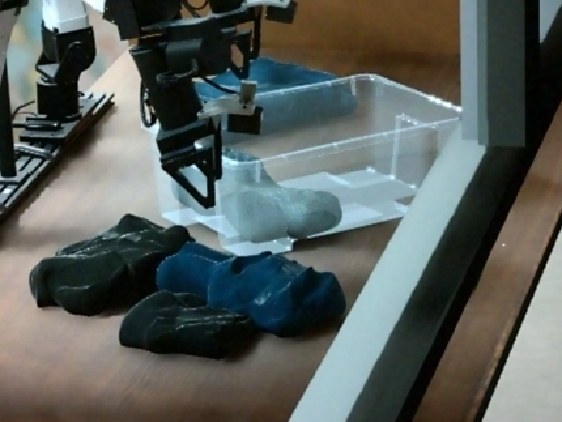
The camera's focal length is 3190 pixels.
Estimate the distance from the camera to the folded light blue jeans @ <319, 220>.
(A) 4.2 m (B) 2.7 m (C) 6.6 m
A
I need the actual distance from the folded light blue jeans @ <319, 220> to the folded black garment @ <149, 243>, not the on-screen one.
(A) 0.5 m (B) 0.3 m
B
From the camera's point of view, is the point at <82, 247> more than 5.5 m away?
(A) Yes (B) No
B
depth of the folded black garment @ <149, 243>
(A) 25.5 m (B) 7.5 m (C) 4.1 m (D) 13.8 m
C
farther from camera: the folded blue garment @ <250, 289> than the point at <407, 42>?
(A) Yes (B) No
B
